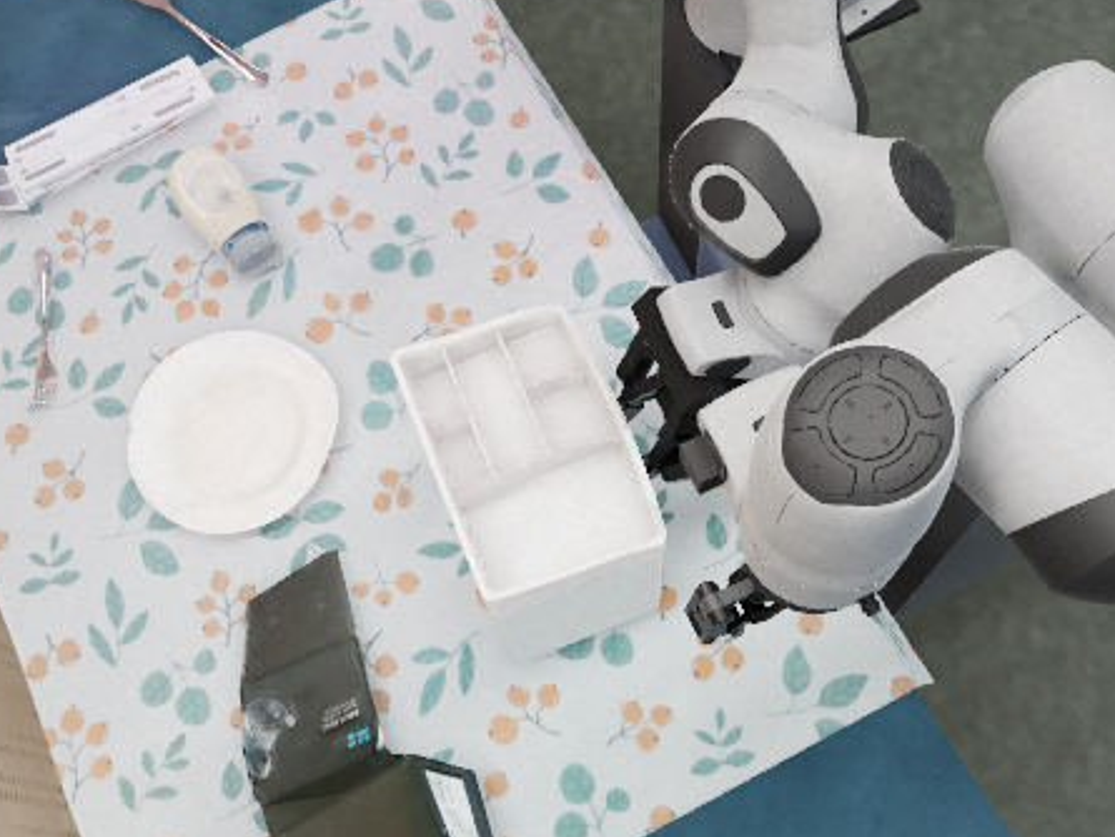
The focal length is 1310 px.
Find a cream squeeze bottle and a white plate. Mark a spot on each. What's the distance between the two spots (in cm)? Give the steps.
Cream squeeze bottle: pixel (204, 184), depth ≈ 129.9 cm
White plate: pixel (204, 462), depth ≈ 124.8 cm
Gap across the image ≈ 27.6 cm
Depth gap = 129.9 - 124.8 = 5.1 cm
Distance = √(gap across the image² + depth gap²) = √(27.6² + 5.1²) = 28.1 cm
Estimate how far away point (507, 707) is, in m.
1.139
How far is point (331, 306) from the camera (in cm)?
129.1
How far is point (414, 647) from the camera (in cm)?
116.6
